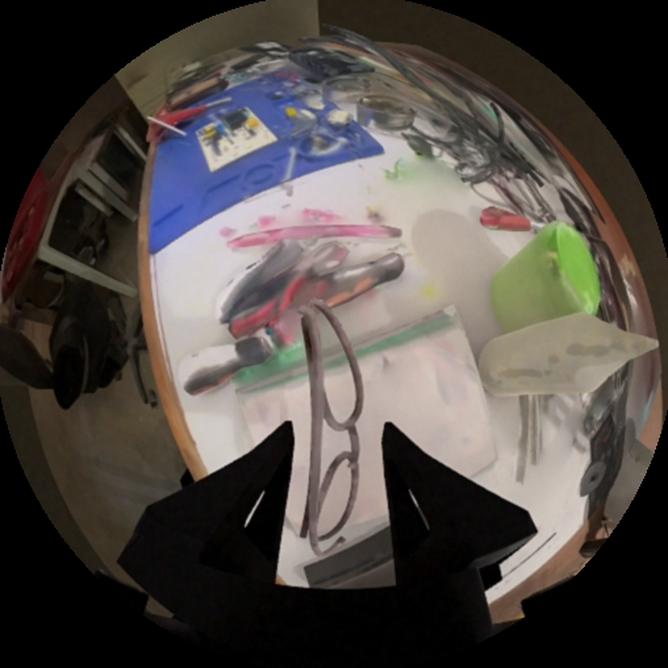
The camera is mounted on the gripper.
| depth of the circuit board seen at (247, 137) | 22.6 cm |
| farther of the white squeeze bottle seen at (570, 368) and pixel (526, 339) | pixel (526, 339) |
| farther-by pixel (446, 321) vs the glasses seen at (316, 374) | 7.7 cm |
| pixel (339, 357) range from camera | 17.5 cm |
| the circuit board seen at (247, 137) ↔ the white squeeze bottle seen at (570, 368) distance | 40.4 cm |
| measured depth of pixel (283, 284) | 18.2 cm |
| Euclidean distance pixel (283, 284) to the glasses seen at (316, 374) | 10.6 cm |
| est. distance pixel (446, 321) to pixel (226, 530) | 19.0 cm |
